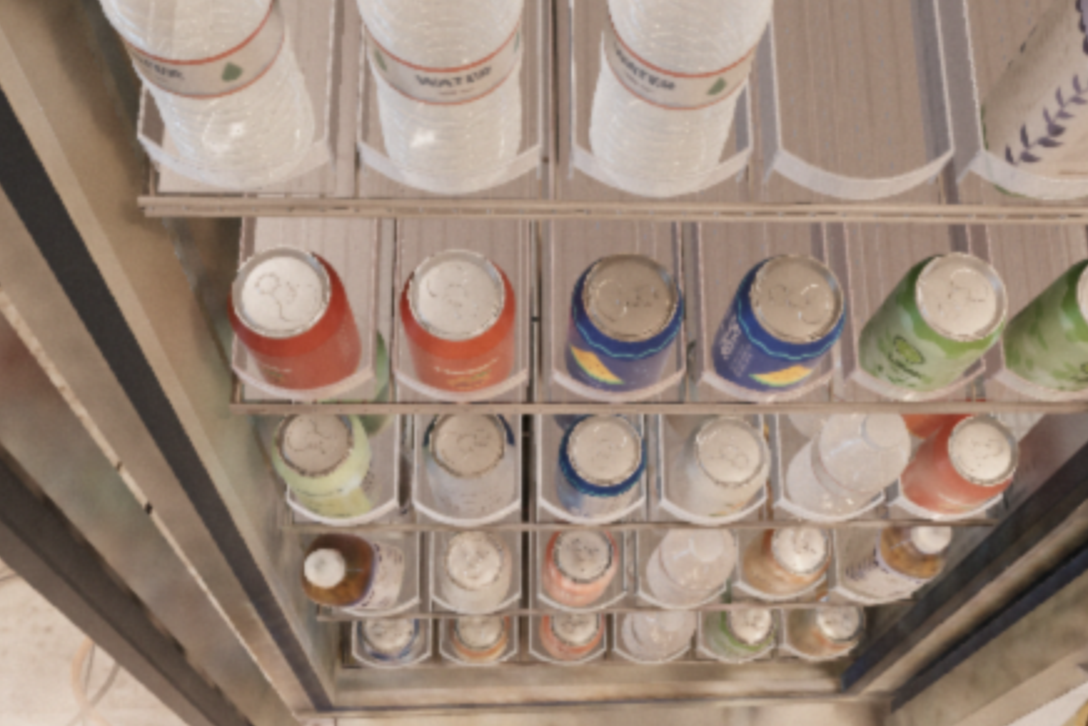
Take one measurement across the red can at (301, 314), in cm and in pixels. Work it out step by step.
Real span ≈ 6.5 cm
Edge pixels: (237, 336), (349, 299)
Apparent span = √((349 - 237)² + (336 - 299)²) = 118 px
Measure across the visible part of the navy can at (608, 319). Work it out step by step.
Real span ≈ 6.3 cm
Edge pixels: (569, 314), (678, 329)
Apparent span = √((678 - 569)² + (329 - 314)²) = 110 px
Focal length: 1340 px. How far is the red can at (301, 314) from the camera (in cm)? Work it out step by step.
Depth = focal length × real span / apparent span = 1340 × 6.5 / 118 = 73.8 cm
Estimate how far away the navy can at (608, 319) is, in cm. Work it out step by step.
Depth = focal length × real span / apparent span = 1340 × 6.3 / 110 = 76.7 cm
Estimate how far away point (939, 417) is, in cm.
105.8
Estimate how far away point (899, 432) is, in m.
0.92
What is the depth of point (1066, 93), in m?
0.57
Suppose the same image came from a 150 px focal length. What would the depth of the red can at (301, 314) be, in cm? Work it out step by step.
Depth = focal length × real span / apparent span = 150 × 6.5 / 118 = 8.3 cm
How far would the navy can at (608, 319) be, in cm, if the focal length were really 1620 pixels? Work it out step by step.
Depth = focal length × real span / apparent span = 1620 × 6.3 / 110 = 92.8 cm
